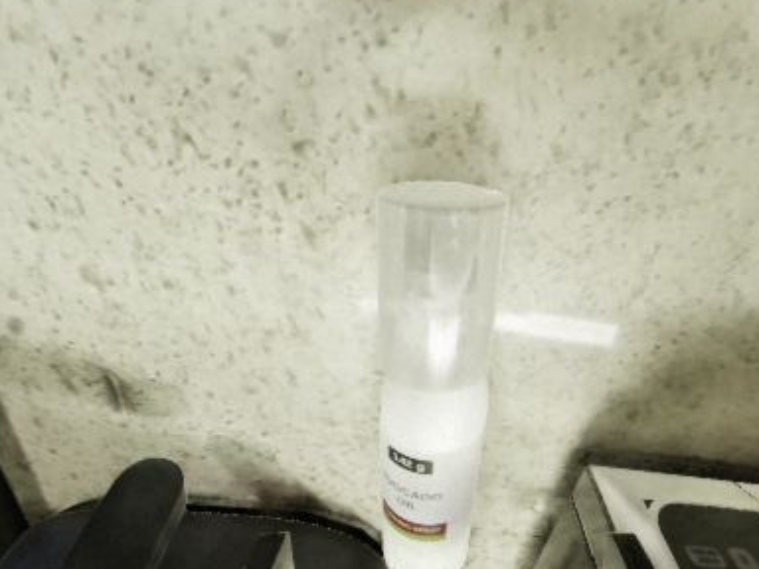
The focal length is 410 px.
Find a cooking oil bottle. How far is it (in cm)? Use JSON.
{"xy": [437, 413], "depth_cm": 17.6}
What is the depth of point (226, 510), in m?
0.28
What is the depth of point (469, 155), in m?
0.18
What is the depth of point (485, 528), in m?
0.30
